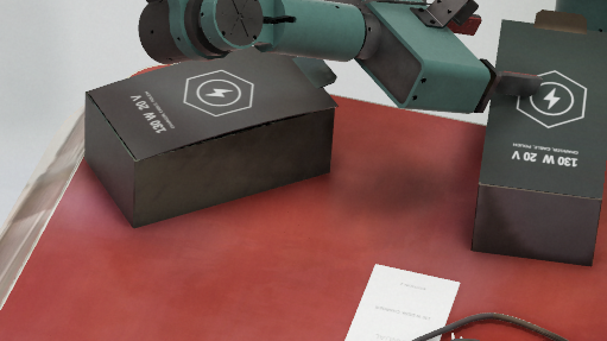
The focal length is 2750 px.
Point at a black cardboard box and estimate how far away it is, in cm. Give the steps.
Pixel: (184, 164)
Edges: (89, 165), (329, 96)
Size in the image = sqrt((329 - 89)**2 + (165 - 96)**2) = 250 px
True size ~ 20.8 cm
Depth = focal length * true size / size in the image = 2750 * 20.8 / 250 = 228.8 cm
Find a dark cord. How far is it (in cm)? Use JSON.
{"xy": [554, 335], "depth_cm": 218.3}
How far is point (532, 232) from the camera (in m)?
2.247
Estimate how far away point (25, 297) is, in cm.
217.5
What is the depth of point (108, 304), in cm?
217.7
